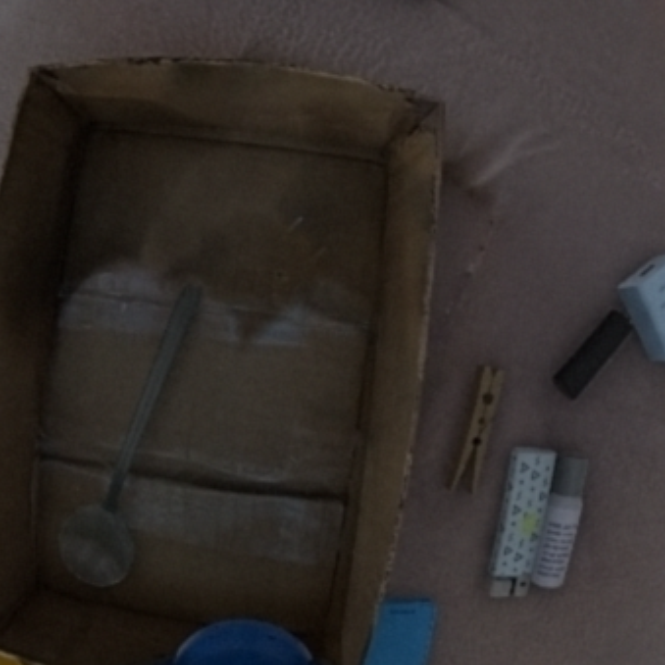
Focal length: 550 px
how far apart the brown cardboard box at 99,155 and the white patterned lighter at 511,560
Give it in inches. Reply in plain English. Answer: Straight-line distance, the brown cardboard box at 99,155 to the white patterned lighter at 511,560: 11.8 in.
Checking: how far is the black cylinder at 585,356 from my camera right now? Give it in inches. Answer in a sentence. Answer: The black cylinder at 585,356 appears at a camera distance of 10.4 in.
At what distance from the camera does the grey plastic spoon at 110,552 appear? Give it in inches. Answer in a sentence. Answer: The range from the camera to the grey plastic spoon at 110,552 is 10.0 in.
